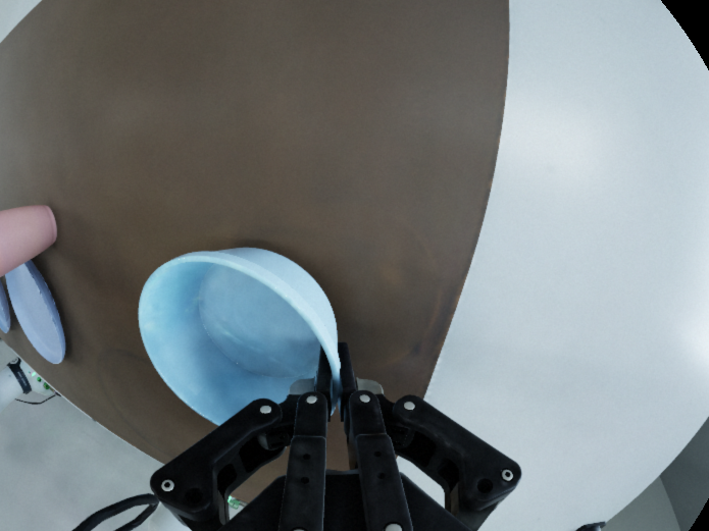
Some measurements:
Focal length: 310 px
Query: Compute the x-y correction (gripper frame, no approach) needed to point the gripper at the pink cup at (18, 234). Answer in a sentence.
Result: The lateral and vertical move bringing the gripper in line with the pink cup at (18, 234) is 35.3 cm left and 5.8 cm up.
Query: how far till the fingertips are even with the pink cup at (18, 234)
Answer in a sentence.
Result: The fingertips would draw level with the pink cup at (18, 234) after a forward move of 10.0 cm.
